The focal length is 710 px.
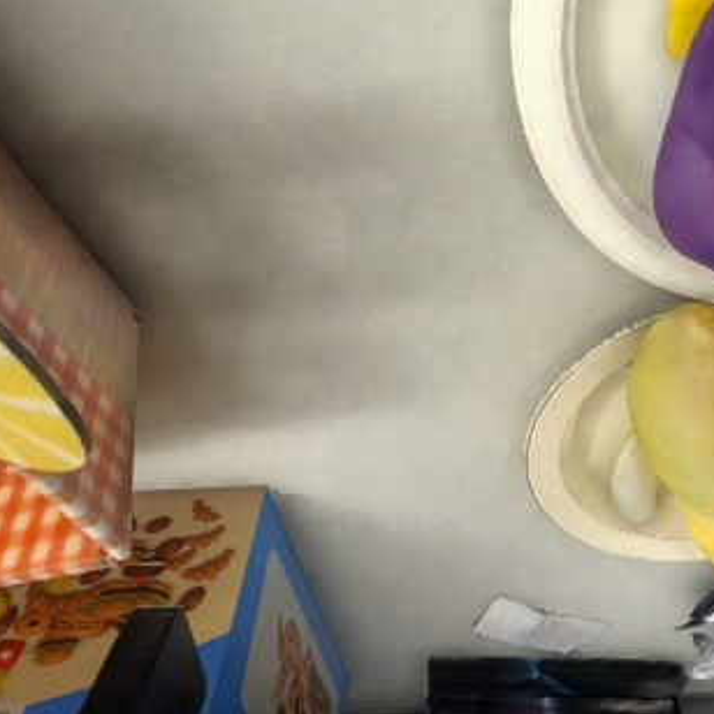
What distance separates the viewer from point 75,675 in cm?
29.3

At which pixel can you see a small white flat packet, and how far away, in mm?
(501, 610), 398 mm

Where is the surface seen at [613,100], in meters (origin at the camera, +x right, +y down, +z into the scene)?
(0.077, -0.076, 0.198)

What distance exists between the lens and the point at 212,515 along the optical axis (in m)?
0.337

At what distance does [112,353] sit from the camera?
25.0 centimetres

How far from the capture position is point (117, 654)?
0.337 feet

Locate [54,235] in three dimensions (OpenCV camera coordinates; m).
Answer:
(-0.095, -0.040, 0.249)

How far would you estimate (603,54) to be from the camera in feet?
0.622

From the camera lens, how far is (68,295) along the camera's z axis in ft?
0.788

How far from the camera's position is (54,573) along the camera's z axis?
8.76 inches

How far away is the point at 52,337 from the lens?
0.726 feet
